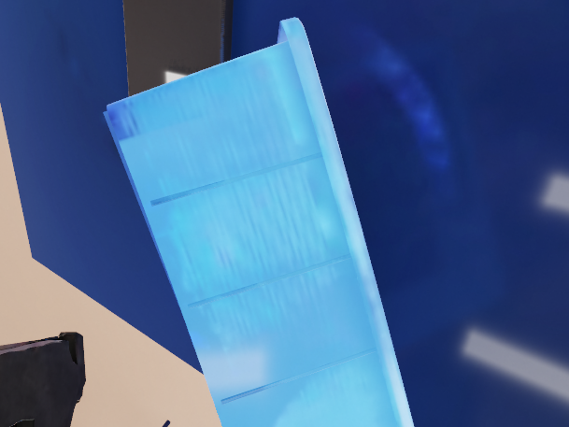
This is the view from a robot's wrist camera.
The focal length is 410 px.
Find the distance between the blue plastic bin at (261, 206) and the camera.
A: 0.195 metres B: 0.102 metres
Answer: B
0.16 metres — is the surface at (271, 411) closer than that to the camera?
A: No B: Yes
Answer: B
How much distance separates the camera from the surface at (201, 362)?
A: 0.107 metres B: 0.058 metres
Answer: A
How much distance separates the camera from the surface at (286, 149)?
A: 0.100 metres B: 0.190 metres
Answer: A
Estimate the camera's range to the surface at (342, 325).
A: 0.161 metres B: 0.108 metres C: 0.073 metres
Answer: B
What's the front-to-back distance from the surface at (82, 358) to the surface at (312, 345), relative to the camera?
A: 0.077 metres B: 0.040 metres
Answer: B
